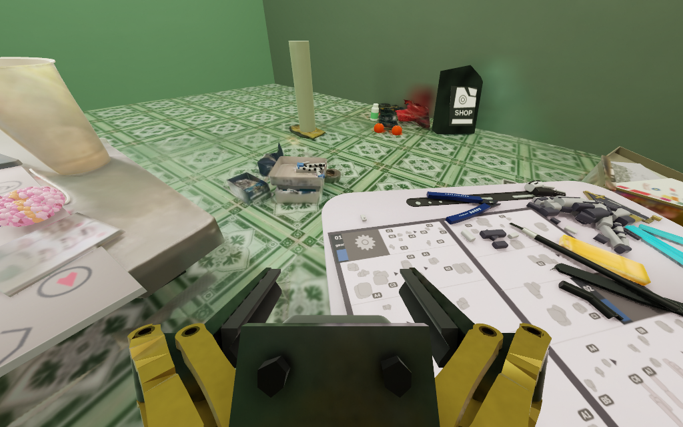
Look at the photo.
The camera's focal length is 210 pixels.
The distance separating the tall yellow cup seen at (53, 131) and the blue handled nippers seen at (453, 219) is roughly 77.9 cm.
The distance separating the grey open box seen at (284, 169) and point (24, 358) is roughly 73.1 cm.
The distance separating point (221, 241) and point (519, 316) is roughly 47.7 cm.
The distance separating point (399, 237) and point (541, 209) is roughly 27.1 cm.
